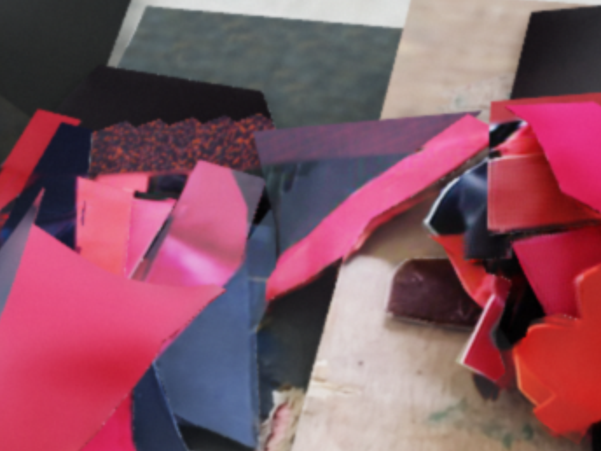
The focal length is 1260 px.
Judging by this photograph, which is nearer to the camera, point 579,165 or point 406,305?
point 579,165

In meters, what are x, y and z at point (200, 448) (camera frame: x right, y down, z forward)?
(-0.052, 0.115, 0.647)

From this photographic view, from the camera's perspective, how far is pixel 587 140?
0.589 metres

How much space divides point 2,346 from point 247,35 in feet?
1.468

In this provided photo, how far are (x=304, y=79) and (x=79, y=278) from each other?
391mm

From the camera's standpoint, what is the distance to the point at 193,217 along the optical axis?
0.736 m

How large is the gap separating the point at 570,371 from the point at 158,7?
44.5 centimetres

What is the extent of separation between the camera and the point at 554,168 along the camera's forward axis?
22.79 inches

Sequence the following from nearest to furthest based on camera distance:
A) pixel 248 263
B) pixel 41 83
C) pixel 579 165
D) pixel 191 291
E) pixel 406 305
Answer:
pixel 191 291, pixel 579 165, pixel 406 305, pixel 248 263, pixel 41 83

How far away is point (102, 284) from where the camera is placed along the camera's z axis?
459mm

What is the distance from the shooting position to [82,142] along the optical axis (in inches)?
29.00

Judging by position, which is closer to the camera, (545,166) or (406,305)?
(545,166)

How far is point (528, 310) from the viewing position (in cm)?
60.6

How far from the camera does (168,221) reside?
2.417 ft

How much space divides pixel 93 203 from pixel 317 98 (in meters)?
0.182

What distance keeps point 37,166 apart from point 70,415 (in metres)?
0.317

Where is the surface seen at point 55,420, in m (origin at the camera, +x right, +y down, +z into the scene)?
(-0.084, 0.067, 0.435)

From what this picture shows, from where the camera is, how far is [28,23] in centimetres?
87.8

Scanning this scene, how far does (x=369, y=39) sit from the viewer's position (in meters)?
0.847

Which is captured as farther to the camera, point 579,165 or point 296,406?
point 296,406

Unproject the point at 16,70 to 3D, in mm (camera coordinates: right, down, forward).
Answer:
(-188, -102, 840)

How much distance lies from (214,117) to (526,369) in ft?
1.001

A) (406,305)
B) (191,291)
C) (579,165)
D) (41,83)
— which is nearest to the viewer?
(191,291)
